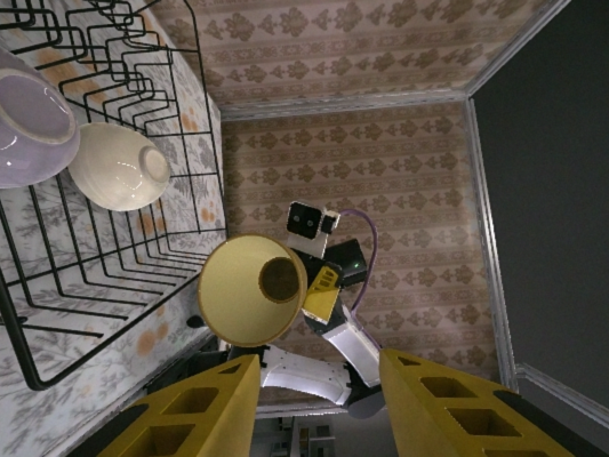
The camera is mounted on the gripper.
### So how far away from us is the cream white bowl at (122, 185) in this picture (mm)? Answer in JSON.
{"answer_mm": 268}

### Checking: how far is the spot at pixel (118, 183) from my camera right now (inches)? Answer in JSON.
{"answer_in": 10.4}

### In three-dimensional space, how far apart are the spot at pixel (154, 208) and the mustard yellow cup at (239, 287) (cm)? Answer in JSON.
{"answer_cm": 33.0}

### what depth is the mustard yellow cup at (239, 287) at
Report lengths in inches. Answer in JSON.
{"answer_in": 7.6}

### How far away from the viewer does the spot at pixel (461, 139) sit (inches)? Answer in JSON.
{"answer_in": 31.0}

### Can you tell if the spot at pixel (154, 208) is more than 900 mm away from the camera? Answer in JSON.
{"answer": false}

